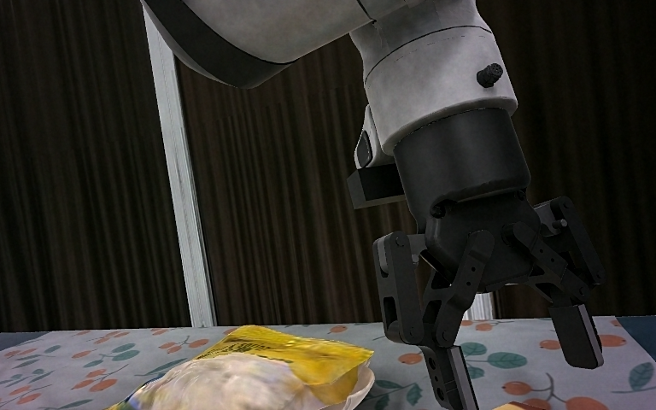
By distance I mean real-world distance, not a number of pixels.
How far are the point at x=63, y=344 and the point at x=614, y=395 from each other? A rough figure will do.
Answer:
75 cm
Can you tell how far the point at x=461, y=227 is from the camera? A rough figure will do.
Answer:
23 cm
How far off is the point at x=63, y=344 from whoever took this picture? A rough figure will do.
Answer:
66 cm
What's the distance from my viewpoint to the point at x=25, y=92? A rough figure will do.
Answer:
90 cm
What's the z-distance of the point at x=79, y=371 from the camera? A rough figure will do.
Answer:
52 cm
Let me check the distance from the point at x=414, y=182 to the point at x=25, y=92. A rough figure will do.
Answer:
102 cm
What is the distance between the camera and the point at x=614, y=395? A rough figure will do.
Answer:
30 cm
